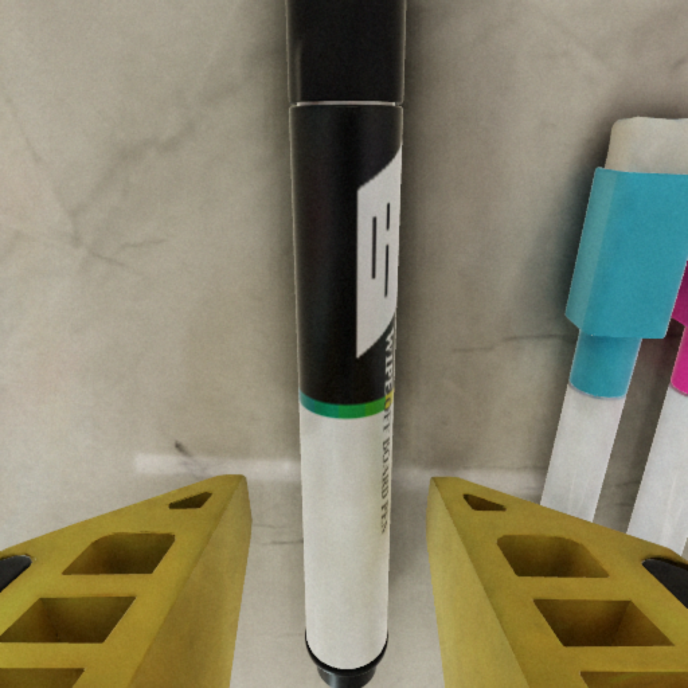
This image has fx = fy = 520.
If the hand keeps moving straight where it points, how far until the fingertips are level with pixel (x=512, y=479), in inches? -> 0.3in
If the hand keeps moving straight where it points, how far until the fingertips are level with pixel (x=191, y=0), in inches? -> 0.8in
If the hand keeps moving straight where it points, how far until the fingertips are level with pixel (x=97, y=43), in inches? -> 0.8in
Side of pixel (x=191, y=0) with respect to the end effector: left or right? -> Left
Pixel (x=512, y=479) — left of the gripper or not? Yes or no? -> No
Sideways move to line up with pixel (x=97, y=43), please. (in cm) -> 3.5cm left
